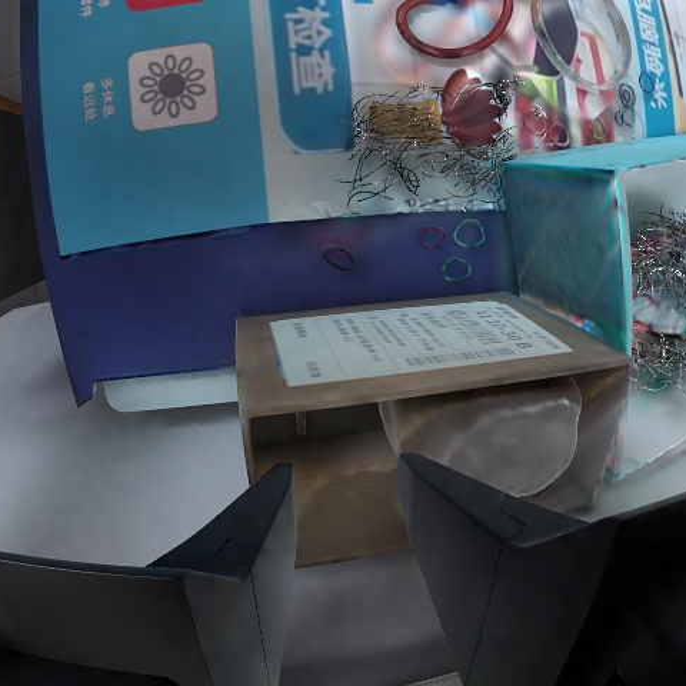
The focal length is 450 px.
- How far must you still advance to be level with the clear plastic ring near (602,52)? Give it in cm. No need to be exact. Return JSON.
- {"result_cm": 16}
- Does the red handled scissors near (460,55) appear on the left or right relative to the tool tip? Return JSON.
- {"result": "right"}
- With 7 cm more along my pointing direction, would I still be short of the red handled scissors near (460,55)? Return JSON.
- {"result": true}
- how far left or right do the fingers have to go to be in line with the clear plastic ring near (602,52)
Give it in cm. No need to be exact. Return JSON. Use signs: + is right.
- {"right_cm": 20}
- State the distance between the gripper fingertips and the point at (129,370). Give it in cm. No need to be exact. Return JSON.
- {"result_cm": 19}
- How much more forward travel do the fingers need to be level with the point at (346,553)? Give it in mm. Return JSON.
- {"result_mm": 63}
